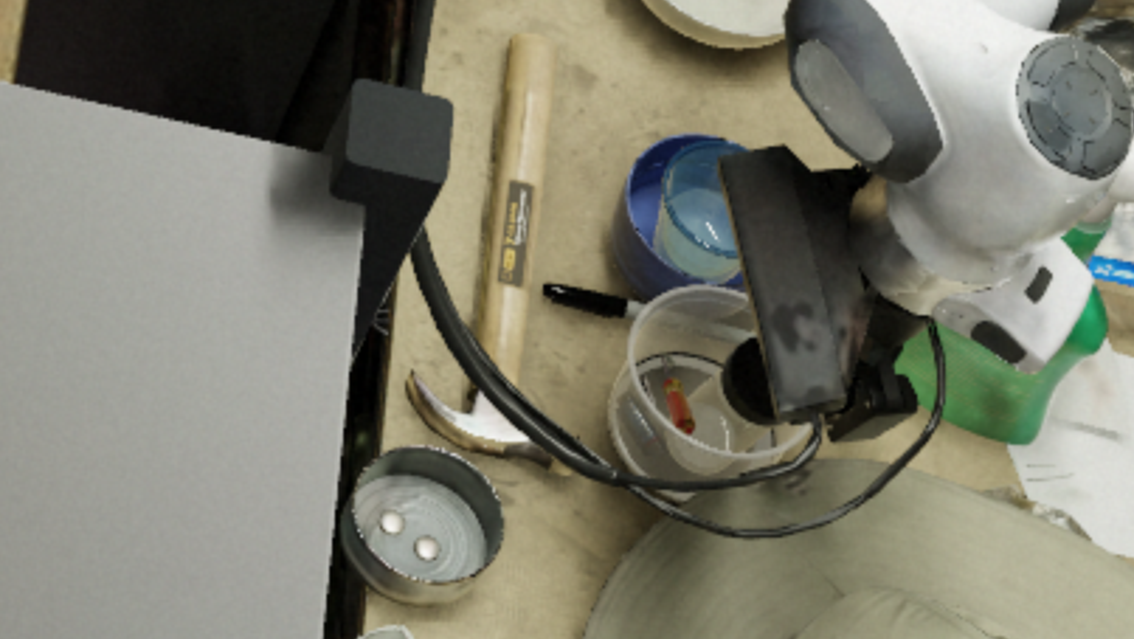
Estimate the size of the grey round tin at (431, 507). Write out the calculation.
Real span ≈ 9.1 cm
Opposite edges: (386, 599), (457, 456)
Span in the image = √((457 - 386)² + (599 - 456)²) = 160 px
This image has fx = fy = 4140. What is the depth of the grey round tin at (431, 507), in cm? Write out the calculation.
Depth = focal length · real span / span in the image = 4140 · 9.1 / 160 = 235.5 cm
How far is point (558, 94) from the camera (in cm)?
250.5
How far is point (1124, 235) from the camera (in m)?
2.549
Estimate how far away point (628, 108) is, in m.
2.517
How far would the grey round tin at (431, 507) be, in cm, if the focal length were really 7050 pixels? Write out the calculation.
Depth = focal length · real span / span in the image = 7050 · 9.1 / 160 = 401.0 cm
